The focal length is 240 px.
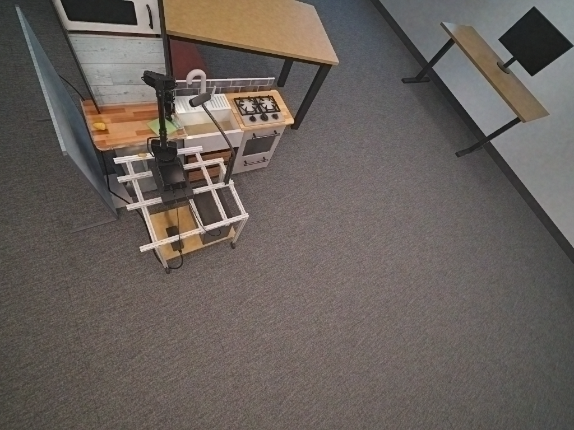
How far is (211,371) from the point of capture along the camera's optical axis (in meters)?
1.324

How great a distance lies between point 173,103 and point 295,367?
1655 mm

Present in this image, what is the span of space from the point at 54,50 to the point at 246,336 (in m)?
2.476

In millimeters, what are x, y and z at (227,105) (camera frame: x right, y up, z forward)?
(-359, 660, 1437)

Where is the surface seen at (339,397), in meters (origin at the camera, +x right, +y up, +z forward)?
(0.328, -1.145, 1.494)

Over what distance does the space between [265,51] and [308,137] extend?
0.936 m

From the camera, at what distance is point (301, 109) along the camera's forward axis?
2069 mm

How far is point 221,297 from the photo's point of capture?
4.893 ft

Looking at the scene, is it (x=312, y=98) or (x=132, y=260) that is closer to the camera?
(x=132, y=260)

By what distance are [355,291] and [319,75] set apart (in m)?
1.656

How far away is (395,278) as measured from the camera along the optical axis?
78.96 inches

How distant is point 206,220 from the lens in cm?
120.2

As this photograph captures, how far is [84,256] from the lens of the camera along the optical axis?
133.5 centimetres

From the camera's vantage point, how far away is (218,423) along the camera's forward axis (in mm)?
1247

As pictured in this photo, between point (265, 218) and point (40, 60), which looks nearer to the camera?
point (40, 60)

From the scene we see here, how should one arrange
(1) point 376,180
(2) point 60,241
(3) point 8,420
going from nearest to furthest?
(3) point 8,420, (2) point 60,241, (1) point 376,180

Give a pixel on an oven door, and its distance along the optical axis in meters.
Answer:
(260, 143), 1.645 meters

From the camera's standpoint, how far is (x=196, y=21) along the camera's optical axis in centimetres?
135.4
